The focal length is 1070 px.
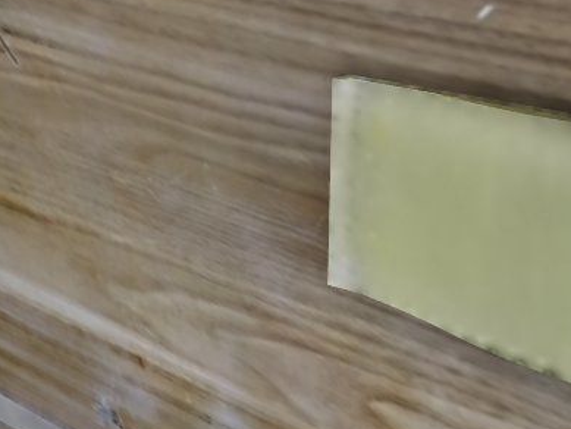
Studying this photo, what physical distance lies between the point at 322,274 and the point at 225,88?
2.70 inches

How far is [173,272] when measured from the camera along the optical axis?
15.95 inches

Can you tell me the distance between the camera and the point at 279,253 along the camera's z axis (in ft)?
1.189

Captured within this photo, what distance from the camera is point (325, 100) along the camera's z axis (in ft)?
1.062

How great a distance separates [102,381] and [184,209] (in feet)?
0.384

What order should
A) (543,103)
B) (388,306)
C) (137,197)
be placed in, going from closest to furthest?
(543,103) → (388,306) → (137,197)

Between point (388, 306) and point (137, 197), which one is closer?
point (388, 306)

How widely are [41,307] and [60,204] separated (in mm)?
62

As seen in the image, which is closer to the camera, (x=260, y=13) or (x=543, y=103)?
(x=543, y=103)

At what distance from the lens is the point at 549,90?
27.2 cm

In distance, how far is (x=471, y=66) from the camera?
0.934ft

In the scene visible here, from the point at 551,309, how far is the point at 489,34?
7.7 cm

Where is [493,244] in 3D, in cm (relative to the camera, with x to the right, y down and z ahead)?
(5.8, 0.8, 29.3)

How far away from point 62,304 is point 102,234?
5.5 centimetres

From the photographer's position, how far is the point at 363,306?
0.345 metres

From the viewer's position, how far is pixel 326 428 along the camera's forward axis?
38.0 centimetres

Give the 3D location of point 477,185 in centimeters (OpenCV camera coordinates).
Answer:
(5.3, -0.8, 29.0)

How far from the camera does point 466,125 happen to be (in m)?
0.286

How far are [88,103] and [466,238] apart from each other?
0.549 ft

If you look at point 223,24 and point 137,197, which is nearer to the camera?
point 223,24

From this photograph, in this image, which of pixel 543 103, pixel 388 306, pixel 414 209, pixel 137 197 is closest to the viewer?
pixel 543 103

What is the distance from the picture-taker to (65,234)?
444 millimetres

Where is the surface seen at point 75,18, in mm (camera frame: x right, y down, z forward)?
(-75, -71, 388)
